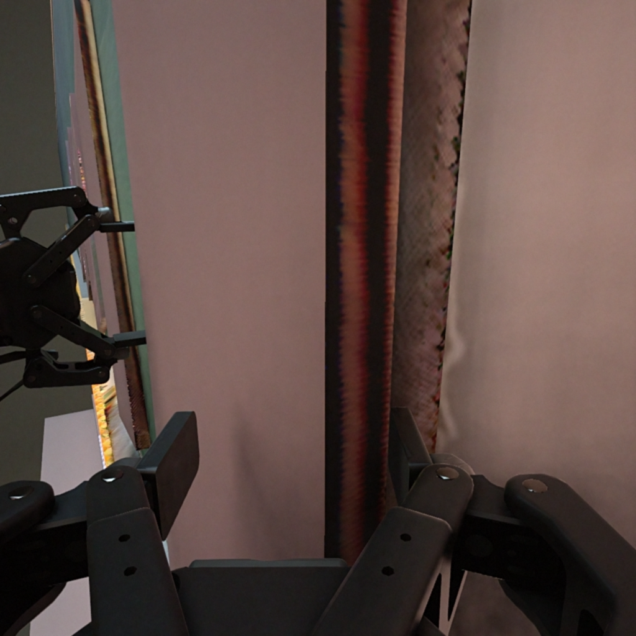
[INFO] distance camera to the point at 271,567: 9 cm
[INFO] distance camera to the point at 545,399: 14 cm
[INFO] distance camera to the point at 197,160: 18 cm
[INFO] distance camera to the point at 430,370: 18 cm
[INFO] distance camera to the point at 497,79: 14 cm
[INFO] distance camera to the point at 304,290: 11 cm
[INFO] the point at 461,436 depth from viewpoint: 17 cm
